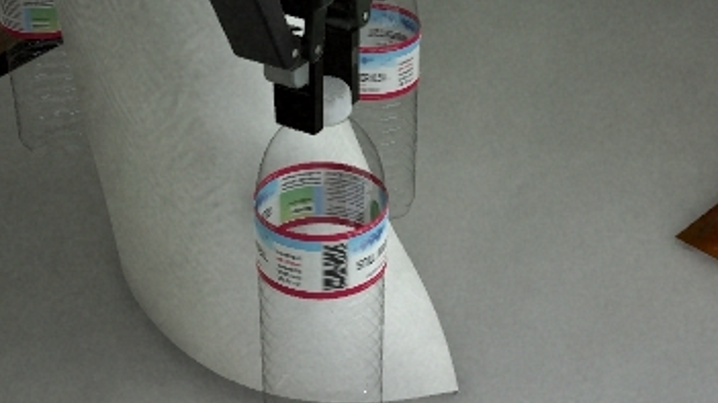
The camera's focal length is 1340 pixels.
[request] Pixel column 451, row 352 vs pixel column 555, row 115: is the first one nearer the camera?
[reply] yes
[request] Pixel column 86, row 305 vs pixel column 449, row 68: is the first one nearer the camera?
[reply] yes
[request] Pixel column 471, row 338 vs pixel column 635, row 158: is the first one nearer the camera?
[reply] yes
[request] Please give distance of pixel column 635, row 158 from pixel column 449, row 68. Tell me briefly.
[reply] Somewhere around 18.9 cm.
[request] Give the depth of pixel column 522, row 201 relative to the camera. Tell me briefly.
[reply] Looks like 92.6 cm.
